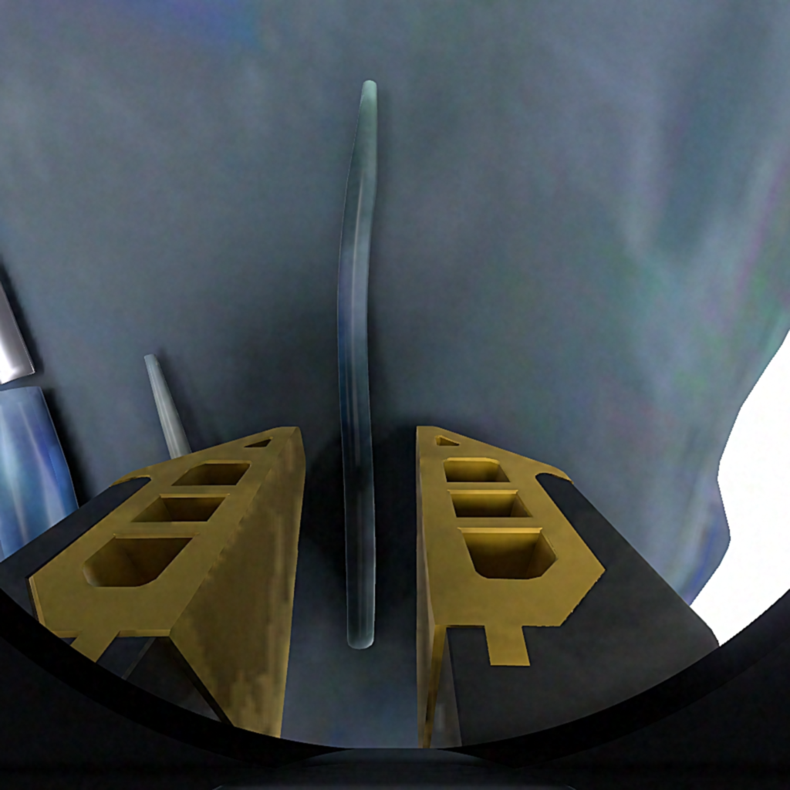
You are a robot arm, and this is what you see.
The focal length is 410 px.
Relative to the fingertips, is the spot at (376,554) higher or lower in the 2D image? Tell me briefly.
In the 2D image, the spot at (376,554) appears lower than the fingertips.
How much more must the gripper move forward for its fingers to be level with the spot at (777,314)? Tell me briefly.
It's 0.027 m.
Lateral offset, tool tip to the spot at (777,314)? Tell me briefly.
My estimate is 0.111 m right.
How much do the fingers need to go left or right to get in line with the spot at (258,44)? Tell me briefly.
Maybe 0.026 m left.
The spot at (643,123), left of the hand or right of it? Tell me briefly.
That's right.
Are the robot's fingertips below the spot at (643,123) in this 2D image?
Yes.
